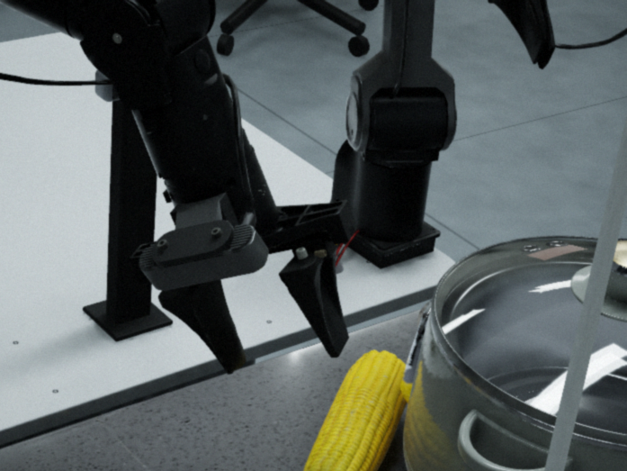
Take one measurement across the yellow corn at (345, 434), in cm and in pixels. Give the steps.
Actual size ≈ 4.6 cm
Endpoints: (322, 424), (386, 453)
Apparent size = √((386 - 322)² + (453 - 424)²) = 70 px
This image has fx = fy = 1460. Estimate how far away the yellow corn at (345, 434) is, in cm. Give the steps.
Distance = focal length · actual size / apparent size = 1460 · 4.6 / 70 = 95.9 cm
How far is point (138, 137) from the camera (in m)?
1.210
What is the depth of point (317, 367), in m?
1.095
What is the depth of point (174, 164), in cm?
84.0
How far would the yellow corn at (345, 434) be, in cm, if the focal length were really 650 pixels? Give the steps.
Distance = focal length · actual size / apparent size = 650 · 4.6 / 70 = 42.7 cm
